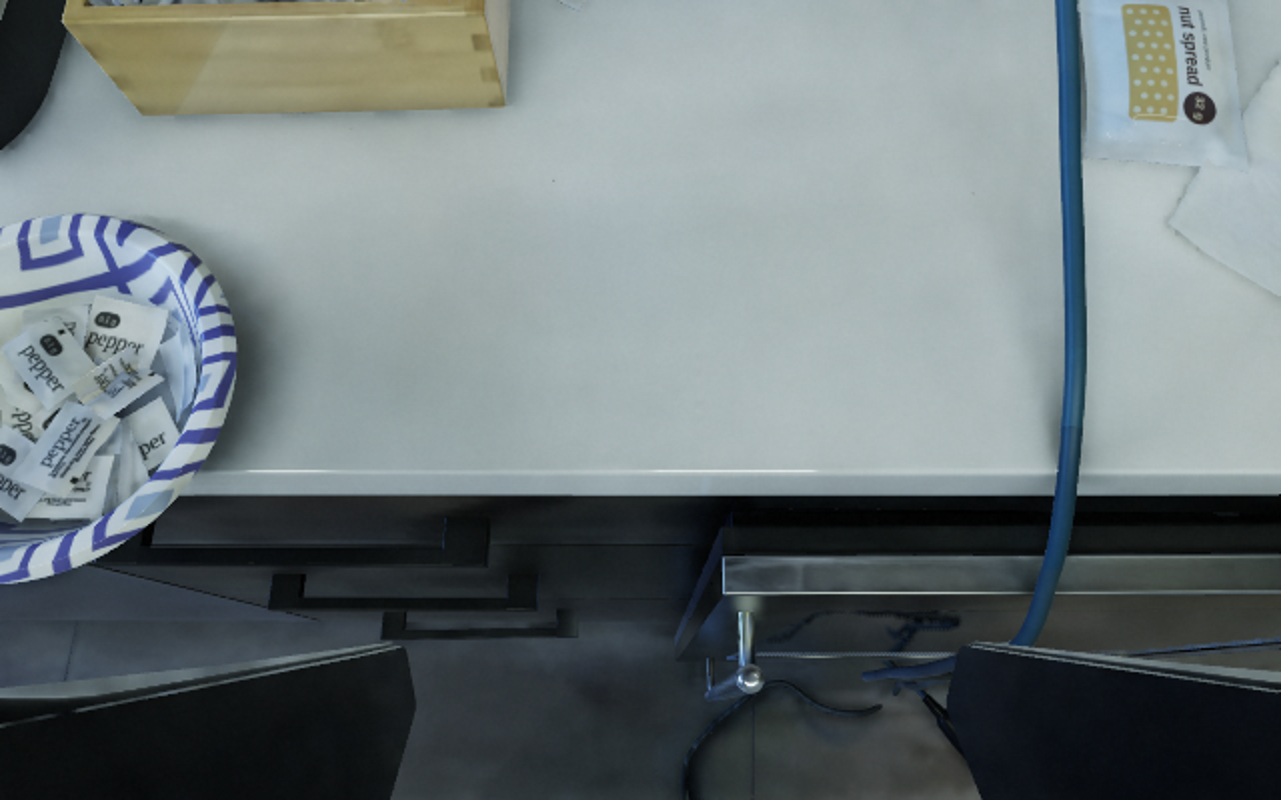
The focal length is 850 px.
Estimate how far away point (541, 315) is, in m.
0.38
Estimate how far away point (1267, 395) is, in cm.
36.0
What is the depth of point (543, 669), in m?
1.15
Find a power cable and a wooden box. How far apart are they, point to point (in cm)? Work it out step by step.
Power cable: pixel (1073, 147), depth ≈ 34.1 cm
Wooden box: pixel (349, 75), depth ≈ 38.7 cm
Difference in the image plane ≈ 30.9 cm
Depth difference = 38.7 - 34.1 = 4.6 cm
Straight-line distance = √(difference in the image plane² + depth difference²) = √(30.9² + 4.6²) = 31.2 cm
